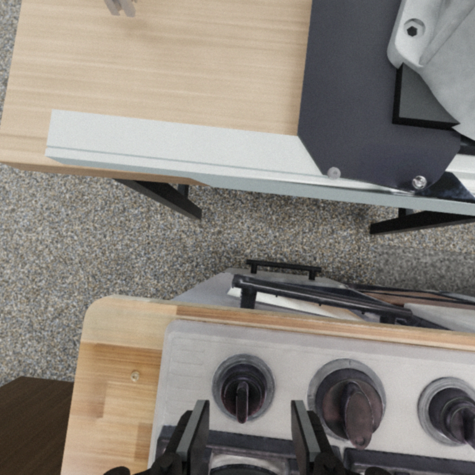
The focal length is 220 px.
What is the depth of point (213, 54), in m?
0.201
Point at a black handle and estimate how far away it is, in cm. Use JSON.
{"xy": [255, 263], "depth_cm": 57.5}
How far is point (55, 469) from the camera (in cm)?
43.1
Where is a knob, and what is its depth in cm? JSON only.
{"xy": [234, 383], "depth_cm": 15.4}
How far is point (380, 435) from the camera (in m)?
0.165
